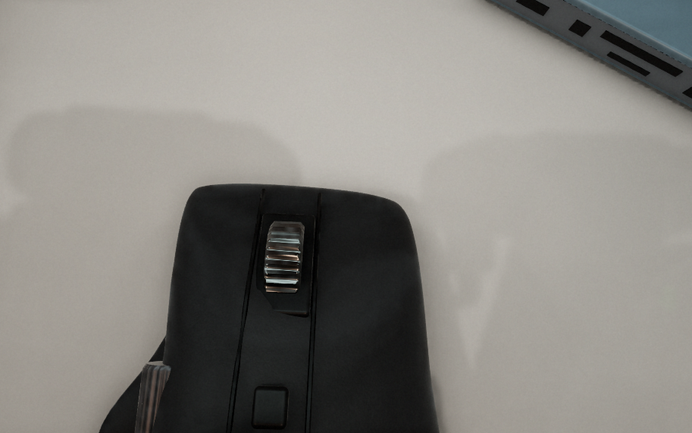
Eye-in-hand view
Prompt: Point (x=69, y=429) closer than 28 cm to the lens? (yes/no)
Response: Yes.

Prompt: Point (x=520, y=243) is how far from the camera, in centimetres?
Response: Approx. 14.3 cm.

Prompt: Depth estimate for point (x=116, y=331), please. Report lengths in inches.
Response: Approx. 5.2 in.

